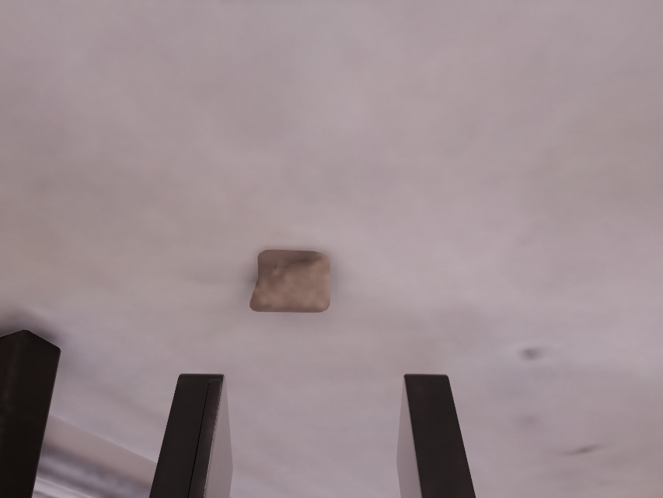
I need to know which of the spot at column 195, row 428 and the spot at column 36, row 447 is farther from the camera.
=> The spot at column 36, row 447
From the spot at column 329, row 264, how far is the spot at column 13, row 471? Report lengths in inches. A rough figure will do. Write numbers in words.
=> Three inches
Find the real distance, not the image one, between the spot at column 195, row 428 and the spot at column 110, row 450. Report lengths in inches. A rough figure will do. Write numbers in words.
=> Three inches
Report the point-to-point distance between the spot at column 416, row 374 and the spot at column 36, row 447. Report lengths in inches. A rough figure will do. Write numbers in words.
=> Three inches
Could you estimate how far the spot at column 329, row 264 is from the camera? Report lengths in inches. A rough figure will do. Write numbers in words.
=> Six inches
